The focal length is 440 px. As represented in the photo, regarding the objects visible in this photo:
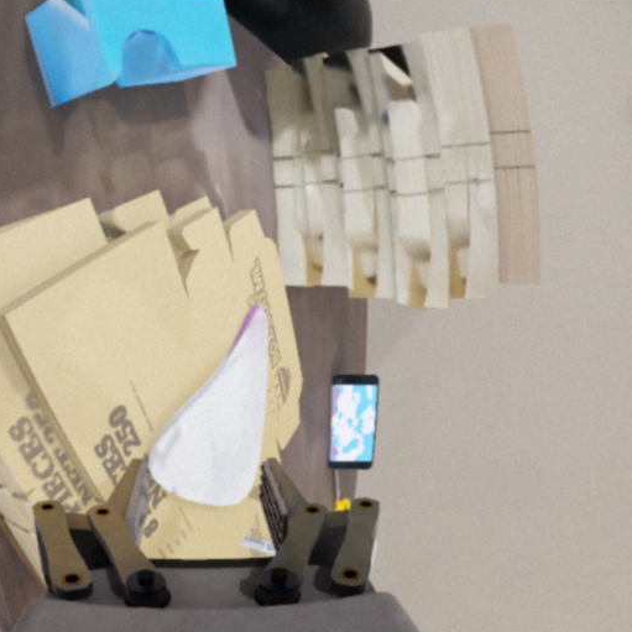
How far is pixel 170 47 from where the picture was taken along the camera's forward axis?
231 millimetres

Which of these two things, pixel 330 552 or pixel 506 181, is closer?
pixel 330 552

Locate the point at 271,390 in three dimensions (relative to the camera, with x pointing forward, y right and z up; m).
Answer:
(0.349, -0.035, -0.059)

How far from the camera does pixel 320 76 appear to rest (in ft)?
1.434

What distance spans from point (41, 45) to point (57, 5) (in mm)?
30

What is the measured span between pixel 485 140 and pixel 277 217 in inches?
9.73

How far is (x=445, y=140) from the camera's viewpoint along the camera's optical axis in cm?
39.1

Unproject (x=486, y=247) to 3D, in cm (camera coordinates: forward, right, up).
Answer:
(41.1, 17.0, 6.2)

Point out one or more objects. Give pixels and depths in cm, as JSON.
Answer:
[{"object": "blue tape dispenser", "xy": [131, 34], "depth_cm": 19.8}, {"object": "black phone", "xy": [358, 443], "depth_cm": 70.5}, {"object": "white curved sheet", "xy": [200, 437], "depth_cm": 24.2}]

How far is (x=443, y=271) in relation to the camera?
1.392ft

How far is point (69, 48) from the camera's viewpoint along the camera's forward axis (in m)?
0.186

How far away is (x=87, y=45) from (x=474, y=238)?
1.200ft

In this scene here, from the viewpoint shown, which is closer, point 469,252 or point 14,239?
point 14,239

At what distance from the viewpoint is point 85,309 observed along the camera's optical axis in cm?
17.5

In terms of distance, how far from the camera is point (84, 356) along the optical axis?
0.175m

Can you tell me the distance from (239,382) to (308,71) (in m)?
0.358

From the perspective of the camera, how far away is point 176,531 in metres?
0.245

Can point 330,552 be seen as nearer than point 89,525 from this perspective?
No
